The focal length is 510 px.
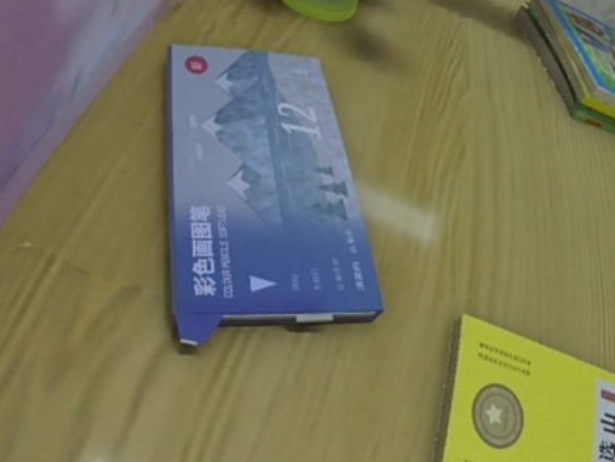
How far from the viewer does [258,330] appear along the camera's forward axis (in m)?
0.240

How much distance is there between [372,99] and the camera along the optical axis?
0.358 m

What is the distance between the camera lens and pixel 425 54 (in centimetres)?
41.6

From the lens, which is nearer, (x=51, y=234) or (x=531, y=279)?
(x=51, y=234)

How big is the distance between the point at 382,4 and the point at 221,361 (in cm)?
36.2

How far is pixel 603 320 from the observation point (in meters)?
0.317

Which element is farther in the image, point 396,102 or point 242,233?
point 396,102

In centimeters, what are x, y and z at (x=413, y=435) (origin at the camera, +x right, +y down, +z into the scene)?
(5.3, 9.8, 23.4)

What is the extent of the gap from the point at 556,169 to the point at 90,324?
1.185 feet

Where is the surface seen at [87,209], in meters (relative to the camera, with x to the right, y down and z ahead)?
(-0.112, -0.012, 0.246)

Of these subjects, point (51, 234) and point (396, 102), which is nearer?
point (51, 234)

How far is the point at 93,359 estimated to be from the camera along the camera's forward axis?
207mm

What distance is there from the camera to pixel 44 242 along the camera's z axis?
0.228m

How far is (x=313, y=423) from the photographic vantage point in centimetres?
22.3

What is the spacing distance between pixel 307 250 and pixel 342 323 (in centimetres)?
4.1

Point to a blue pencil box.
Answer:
[230,110]

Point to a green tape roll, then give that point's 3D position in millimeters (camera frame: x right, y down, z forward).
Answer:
[338,3], at (30, -189, 401)

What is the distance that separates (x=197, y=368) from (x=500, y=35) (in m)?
0.453

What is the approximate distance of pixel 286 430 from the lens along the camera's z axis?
0.218 meters
